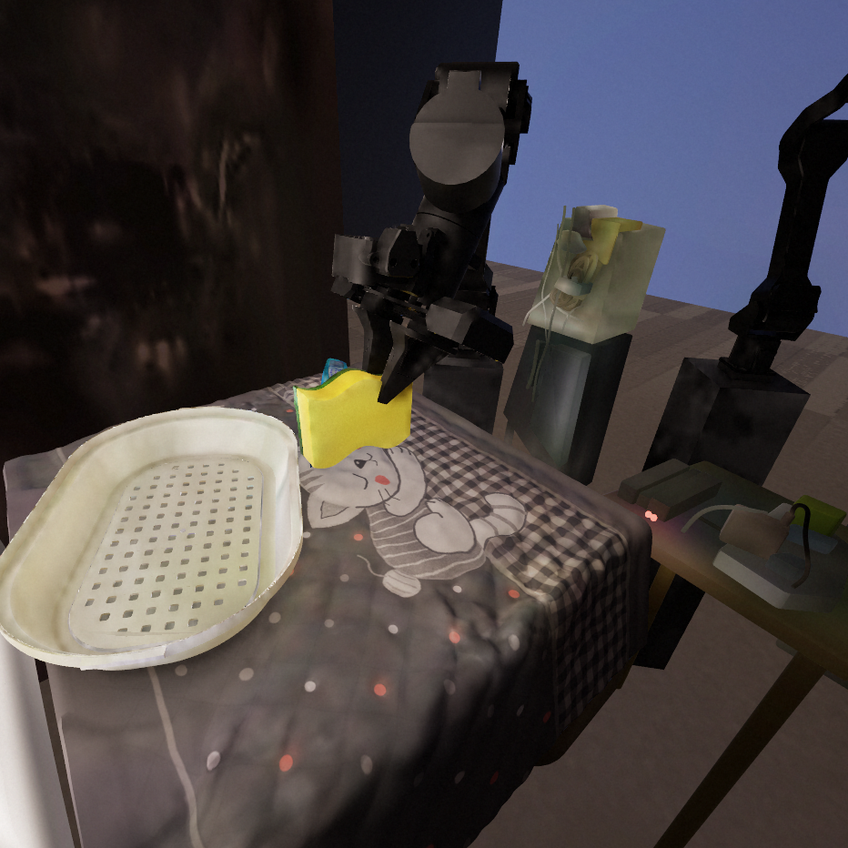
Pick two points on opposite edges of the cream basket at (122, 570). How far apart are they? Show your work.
True size: about 22.3 cm
Edges: (4, 549), (302, 528)
Size in pixels = sqrt((302 - 4)^2 + (549 - 528)^2) = 299 px
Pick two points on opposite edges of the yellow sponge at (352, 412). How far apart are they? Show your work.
True size: about 10.6 cm
Edges: (298, 430), (412, 394)
Size in pixels = sqrt((412 - 298)^2 + (430 - 394)^2) = 120 px
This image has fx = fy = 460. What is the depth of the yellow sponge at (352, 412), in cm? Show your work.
Distance from the camera = focal length * true size / size in pixels = 460 * 10.6 / 120 = 40.6 cm
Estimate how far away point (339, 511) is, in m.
0.468
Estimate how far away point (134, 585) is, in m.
0.374
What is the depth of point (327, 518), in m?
0.459
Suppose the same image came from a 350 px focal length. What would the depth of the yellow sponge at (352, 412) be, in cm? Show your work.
Distance from the camera = focal length * true size / size in pixels = 350 * 10.6 / 120 = 30.9 cm
